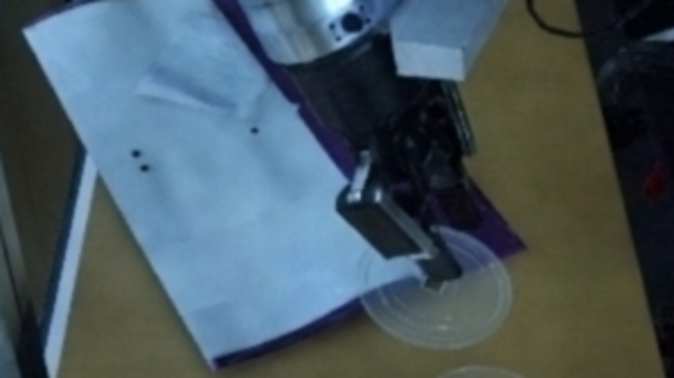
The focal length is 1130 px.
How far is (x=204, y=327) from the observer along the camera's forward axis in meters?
0.872

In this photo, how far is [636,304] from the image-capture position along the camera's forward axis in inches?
36.41

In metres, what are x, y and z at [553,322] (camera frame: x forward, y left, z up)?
(0.908, -0.170, -0.106)

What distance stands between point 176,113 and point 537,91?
1.133 feet

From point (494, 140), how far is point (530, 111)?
0.056 meters

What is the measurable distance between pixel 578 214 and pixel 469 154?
0.904 ft

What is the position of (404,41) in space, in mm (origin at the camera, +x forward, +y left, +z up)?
(582, -34, 76)

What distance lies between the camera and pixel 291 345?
87.8 centimetres

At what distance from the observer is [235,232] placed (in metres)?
0.950

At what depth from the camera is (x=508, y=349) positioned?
887 millimetres

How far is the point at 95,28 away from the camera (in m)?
1.117

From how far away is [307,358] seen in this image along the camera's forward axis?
0.870 metres

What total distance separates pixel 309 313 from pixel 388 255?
8.50 inches

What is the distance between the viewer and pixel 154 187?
97.8 cm

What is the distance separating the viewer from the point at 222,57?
110.3 cm

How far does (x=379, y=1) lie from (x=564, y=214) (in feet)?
1.375

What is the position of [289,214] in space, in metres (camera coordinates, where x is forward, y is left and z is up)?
(0.963, 0.040, -0.022)
